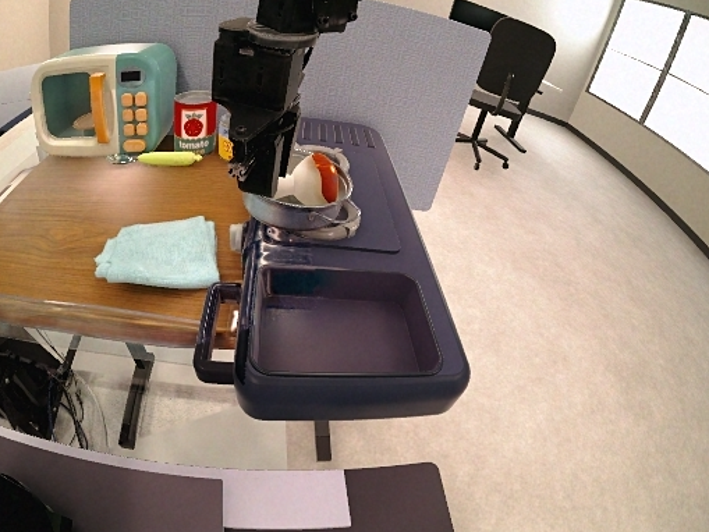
Prompt: What is the depth value of the spoon at (163, 158)? Answer in centimeters.
Response: 44 cm

Prompt: At what distance from the camera does the point at (124, 18) appear? Answer in centimeters.
Response: 40 cm

Prompt: Estimate the camera's range to the dark blue toy stove at (375, 355). Answer in centimeters.
Response: 27 cm

Prompt: Checking: how far is the blue cloth at (178, 244) from the tomato sauce can at (192, 106)? Answer in centimeters.
Response: 22 cm

Prompt: I want to know how far the tomato sauce can at (192, 106) is from the camera. Answer in centimeters.
Response: 43 cm

Prompt: In this picture, how far from the camera is the point at (524, 380)? Answer in centimeters.
Response: 111 cm

Prompt: What is the distance between the camera and the point at (144, 92)? Answer in centimeters.
Response: 40 cm

